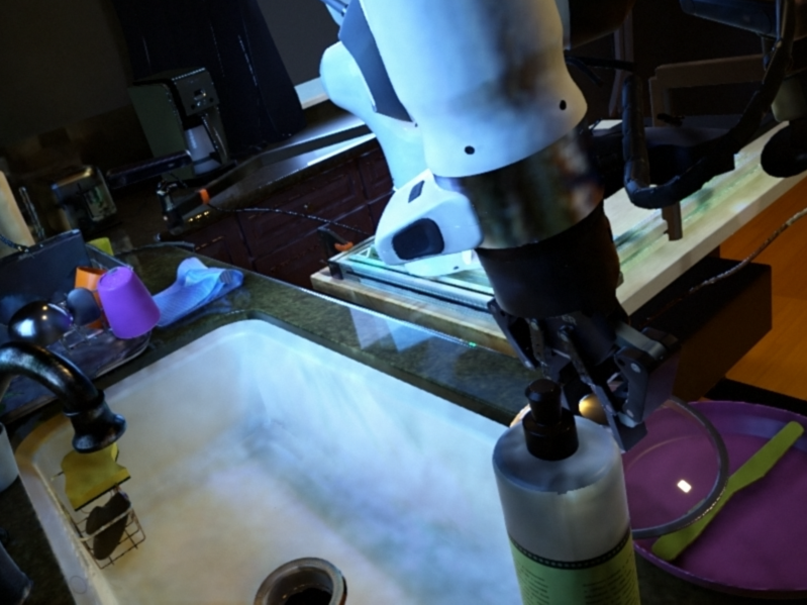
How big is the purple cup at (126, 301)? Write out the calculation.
Physical span ≈ 9.9 cm
Edges: (112, 273), (143, 334)
Span in the image = sqrt((143 - 112)^2 + (334 - 273)^2) = 68 px
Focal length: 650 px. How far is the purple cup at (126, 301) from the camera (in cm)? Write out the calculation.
Distance from the camera = focal length * physical span / span in the image = 650 * 9.9 / 68 = 94.6 cm
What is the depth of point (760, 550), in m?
0.428
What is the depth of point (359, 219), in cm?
215.5
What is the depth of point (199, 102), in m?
2.062
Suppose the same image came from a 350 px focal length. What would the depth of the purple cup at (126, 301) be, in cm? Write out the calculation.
Distance from the camera = focal length * physical span / span in the image = 350 * 9.9 / 68 = 51.0 cm
